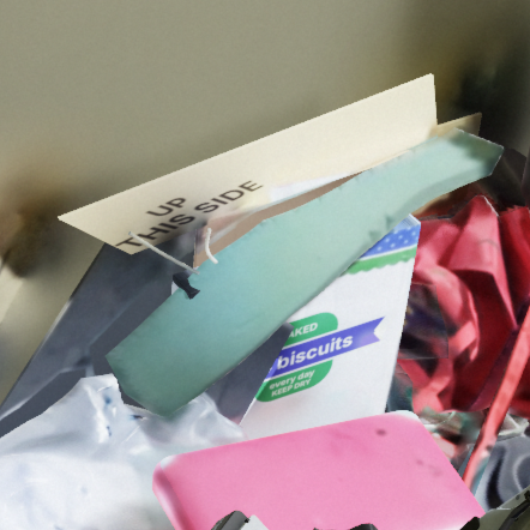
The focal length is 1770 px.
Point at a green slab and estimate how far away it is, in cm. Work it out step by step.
Position in the image: (276, 265)
Edges: (122, 388), (462, 130)
Size in the image = √((462 - 122)² + (388 - 130)²) = 427 px
Real size ≈ 49.1 cm
Distance from the camera = focal length × real size / size in the image = 1770 × 49.1 / 427 = 203.5 cm
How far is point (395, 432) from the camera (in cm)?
189.5
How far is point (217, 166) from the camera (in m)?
1.884
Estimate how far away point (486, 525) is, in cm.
123.8
